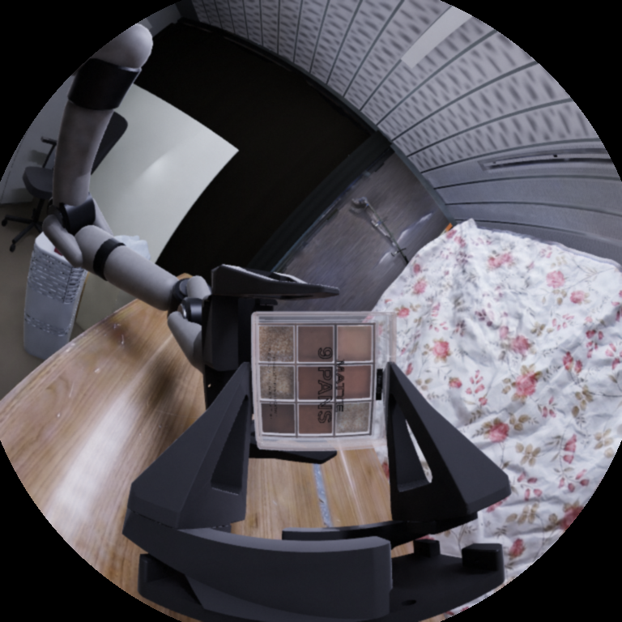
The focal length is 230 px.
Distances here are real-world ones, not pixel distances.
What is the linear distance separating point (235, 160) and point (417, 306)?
1.679 metres

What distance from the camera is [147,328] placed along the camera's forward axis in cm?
34.6

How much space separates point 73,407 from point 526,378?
2.488 feet

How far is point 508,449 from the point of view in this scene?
0.959 ft

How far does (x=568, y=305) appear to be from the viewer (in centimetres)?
32.1

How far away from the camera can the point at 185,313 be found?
22.5cm

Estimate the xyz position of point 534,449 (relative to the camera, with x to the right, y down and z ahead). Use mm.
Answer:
(440, 274, 243)

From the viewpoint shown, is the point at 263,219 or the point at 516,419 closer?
the point at 516,419

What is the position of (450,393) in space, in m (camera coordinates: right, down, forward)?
(0.354, 0.208, 0.489)

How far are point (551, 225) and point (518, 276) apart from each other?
1.057 metres

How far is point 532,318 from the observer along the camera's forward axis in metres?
0.393

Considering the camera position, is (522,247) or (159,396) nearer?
(159,396)

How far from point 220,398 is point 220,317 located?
81 millimetres

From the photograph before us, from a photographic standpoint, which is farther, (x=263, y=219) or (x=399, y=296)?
(x=263, y=219)

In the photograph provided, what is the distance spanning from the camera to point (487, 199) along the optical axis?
123.9 cm

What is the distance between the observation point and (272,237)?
5.583ft

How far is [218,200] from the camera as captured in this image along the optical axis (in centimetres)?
160.5
